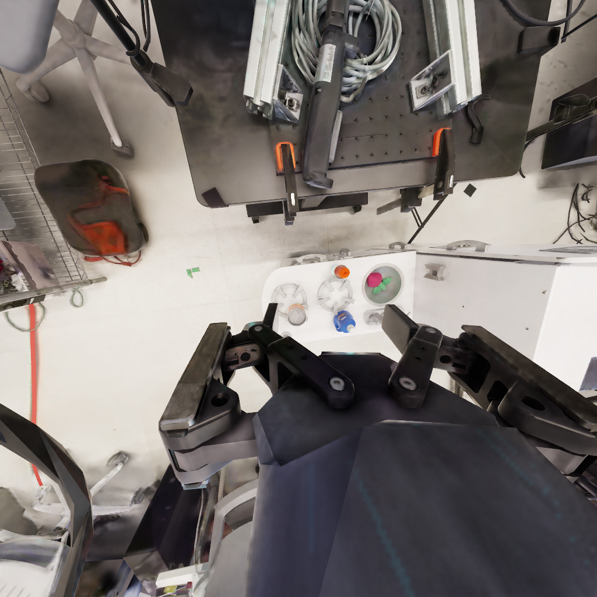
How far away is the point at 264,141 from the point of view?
1.057 feet

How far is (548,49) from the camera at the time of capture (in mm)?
322

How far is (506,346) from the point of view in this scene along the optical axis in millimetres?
92

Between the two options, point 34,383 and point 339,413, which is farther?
point 34,383

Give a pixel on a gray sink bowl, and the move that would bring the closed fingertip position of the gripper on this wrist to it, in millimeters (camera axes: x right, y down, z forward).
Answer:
[395,287], offset (353, -52, 598)

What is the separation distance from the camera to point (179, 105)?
0.300 m

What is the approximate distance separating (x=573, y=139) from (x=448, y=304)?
127.6cm

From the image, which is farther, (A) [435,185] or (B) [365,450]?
(A) [435,185]

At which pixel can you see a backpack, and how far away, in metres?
(97, 225), 0.871 metres

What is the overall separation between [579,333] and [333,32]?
0.683 metres

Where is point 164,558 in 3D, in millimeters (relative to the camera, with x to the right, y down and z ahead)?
(-715, 1385, 1048)

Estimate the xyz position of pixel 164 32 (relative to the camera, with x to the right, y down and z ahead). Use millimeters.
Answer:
(-188, -373, 276)

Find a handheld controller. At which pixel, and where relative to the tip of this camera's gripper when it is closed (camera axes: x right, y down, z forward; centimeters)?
(319, 140), offset (0.5, -24.2, 12.2)

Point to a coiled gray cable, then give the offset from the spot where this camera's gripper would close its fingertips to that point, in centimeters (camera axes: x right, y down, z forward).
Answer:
(383,20), offset (9.3, -39.6, 10.4)

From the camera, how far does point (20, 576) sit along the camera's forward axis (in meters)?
0.921

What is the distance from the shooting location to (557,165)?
1079mm

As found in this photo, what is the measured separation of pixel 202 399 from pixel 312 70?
0.428m

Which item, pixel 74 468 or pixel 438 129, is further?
pixel 438 129

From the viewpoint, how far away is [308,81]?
0.290m

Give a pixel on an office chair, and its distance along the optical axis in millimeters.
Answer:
(21, 45), 466 millimeters

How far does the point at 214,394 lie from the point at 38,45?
0.980 meters

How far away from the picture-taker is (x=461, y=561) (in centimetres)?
2.2
